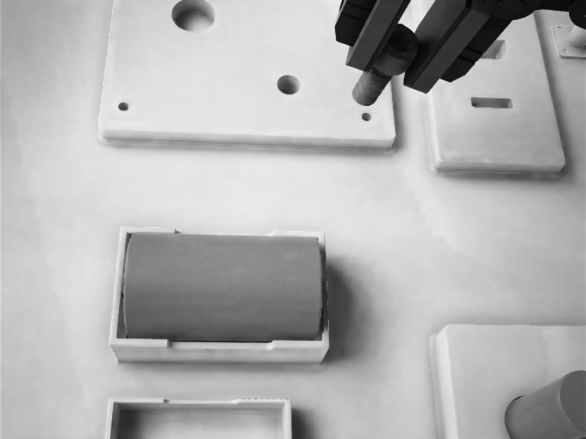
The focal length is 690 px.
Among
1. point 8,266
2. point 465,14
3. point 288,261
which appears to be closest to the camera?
point 465,14

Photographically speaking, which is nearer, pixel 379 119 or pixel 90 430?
pixel 90 430

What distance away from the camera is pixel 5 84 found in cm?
26.0

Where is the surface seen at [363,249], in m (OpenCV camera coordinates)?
(0.025, 0.011, 0.245)

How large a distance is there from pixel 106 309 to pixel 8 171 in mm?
64

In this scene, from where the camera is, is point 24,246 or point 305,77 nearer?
point 24,246

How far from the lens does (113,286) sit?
23.0 centimetres

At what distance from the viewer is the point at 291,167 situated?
257mm

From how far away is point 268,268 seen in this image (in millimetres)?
203

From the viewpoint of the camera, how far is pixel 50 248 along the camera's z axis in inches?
9.21

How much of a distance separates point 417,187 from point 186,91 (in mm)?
94

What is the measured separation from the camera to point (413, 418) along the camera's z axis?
22.1 cm

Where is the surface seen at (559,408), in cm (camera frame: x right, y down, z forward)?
(6.9, 4.9, 17.7)

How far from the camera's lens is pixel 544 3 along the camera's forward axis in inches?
6.36

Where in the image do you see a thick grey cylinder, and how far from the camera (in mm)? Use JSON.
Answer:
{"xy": [284, 273], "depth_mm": 203}

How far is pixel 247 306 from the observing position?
7.91 inches

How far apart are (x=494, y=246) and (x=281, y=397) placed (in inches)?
3.76

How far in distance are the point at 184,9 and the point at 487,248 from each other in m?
0.154
